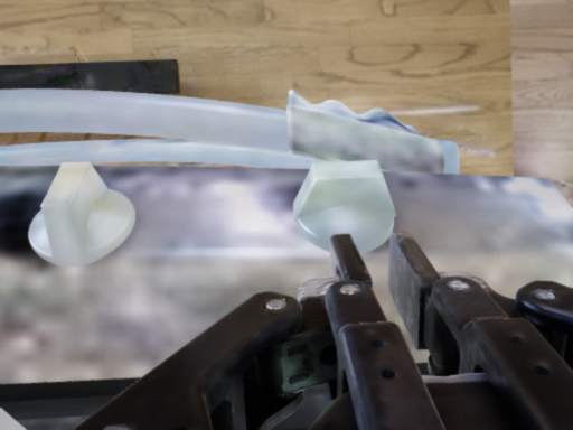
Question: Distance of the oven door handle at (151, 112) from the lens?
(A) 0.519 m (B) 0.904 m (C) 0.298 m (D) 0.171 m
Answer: (C)

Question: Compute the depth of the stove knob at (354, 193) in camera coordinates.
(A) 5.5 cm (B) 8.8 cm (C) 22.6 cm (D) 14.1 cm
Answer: (C)

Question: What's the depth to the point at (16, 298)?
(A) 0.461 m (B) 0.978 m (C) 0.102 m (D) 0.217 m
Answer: (D)

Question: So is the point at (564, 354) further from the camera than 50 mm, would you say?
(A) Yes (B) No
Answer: (A)

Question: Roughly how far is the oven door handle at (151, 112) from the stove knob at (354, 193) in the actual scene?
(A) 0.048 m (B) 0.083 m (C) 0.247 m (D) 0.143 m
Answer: (D)

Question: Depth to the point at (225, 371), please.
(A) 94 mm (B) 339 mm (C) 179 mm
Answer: (A)

